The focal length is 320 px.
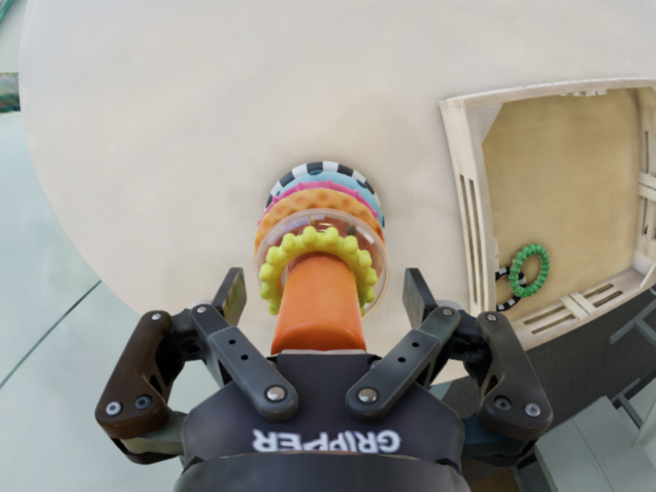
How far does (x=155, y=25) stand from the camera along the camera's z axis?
0.220 meters

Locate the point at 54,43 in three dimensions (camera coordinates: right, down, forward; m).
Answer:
(-0.313, -0.232, 0.211)

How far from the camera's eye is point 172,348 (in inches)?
4.55

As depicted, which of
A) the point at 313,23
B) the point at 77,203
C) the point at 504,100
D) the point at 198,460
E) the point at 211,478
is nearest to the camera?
the point at 211,478

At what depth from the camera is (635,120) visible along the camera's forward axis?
0.241m

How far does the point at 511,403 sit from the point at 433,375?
0.144ft

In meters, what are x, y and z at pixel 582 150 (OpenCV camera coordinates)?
(0.285, -0.106, 0.262)

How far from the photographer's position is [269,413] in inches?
2.97

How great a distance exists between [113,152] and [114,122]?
1.25 inches

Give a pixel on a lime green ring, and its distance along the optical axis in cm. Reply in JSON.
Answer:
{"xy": [283, 258], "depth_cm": 16.6}

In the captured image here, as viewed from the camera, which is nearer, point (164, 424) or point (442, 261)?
point (164, 424)

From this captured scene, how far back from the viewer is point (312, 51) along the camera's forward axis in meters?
0.239

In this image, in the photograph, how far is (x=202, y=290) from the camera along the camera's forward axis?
33.2cm

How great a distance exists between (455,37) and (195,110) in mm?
250

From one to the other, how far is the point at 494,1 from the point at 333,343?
1.081 ft

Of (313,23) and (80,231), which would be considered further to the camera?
(80,231)

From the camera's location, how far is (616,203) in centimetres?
28.5

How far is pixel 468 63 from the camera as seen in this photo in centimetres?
24.0
